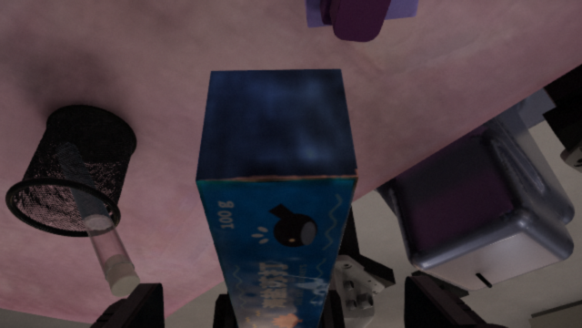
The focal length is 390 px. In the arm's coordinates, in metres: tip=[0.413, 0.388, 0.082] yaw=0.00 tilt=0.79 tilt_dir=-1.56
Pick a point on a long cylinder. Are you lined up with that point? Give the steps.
Long cylinder: at (97, 214)
Where the gripper would land if lowered vertically: (283, 253)
Offset right in the picture ≈ -0.146 m
Offset up in the picture ≈ -0.133 m, after correcting for the viewing angle (in raw pixels, the point is above the landing spot)
Picture right, in the arm's axes = (cos(yaw), sin(yaw)) = (cos(0.00), sin(0.00)) = (1.000, 0.000)
Picture up, in the arm's axes = (-sin(yaw), cos(yaw)) = (0.000, 1.000)
Move = offset right × picture right + offset up × picture up = -0.146 × (1.000, 0.000) + (-0.133) × (0.000, 1.000) = (-0.146, -0.133) m
Target = tip + move = (0.413, 0.388) + (-0.146, -0.133) = (0.267, 0.255) m
Length of the move = √((-0.146)² + (-0.133)²) = 0.197 m
Lined up (within 0.02 m)? 0.197 ≥ 0.02, so no
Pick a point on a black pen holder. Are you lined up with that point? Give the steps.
Black pen holder: at (78, 125)
Where the gripper would land if lowered vertically: (283, 253)
Offset right in the picture ≈ -0.179 m
Offset up in the picture ≈ -0.117 m, after correcting for the viewing angle (in raw pixels, the point is above the landing spot)
Picture right, in the arm's axes = (cos(yaw), sin(yaw)) = (cos(0.00), sin(0.00)) = (1.000, 0.000)
Picture up, in the arm's axes = (-sin(yaw), cos(yaw)) = (0.000, 1.000)
Move = offset right × picture right + offset up × picture up = -0.179 × (1.000, 0.000) + (-0.117) × (0.000, 1.000) = (-0.179, -0.117) m
Target = tip + move = (0.413, 0.388) + (-0.179, -0.117) = (0.234, 0.271) m
Length of the move = √((-0.179)² + (-0.117)²) = 0.214 m
Lined up (within 0.02 m)? 0.214 ≥ 0.02, so no
